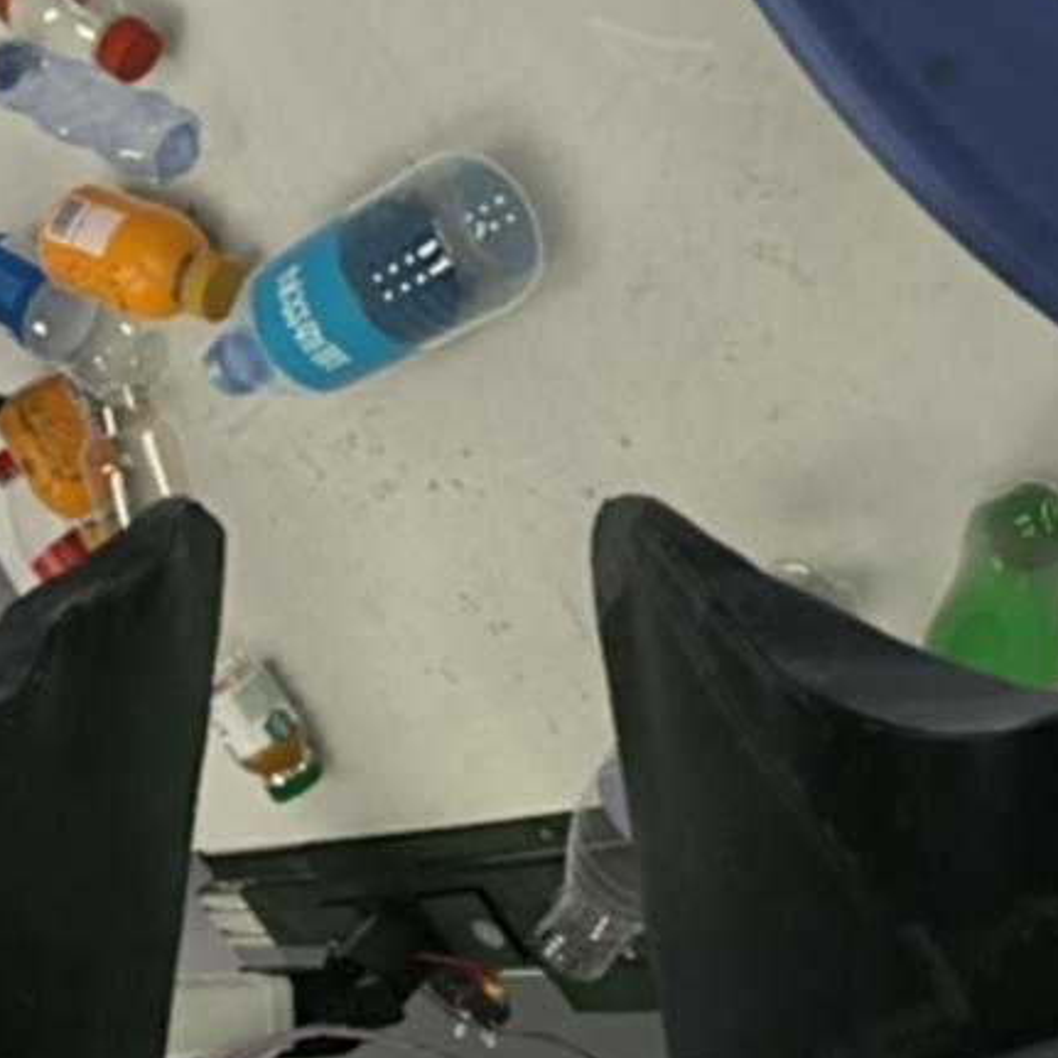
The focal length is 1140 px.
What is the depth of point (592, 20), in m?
0.443
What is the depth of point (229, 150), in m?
0.598
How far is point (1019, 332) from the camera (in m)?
0.383
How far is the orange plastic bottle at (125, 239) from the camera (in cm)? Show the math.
True size ≈ 6.1 cm
Endpoints: (100, 302), (141, 201)
Size in pixels = sqrt((141 - 100)^2 + (302 - 201)^2) = 109 px
Depth = focal length * true size / size in pixels = 1140 * 6.1 / 109 = 63.8 cm
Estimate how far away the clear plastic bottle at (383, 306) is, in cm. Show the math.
True size ≈ 7.3 cm
Endpoints: (337, 213), (409, 358)
Size in pixels = sqrt((409 - 337)^2 + (358 - 213)^2) = 162 px
Depth = focal length * true size / size in pixels = 1140 * 7.3 / 162 = 51.4 cm
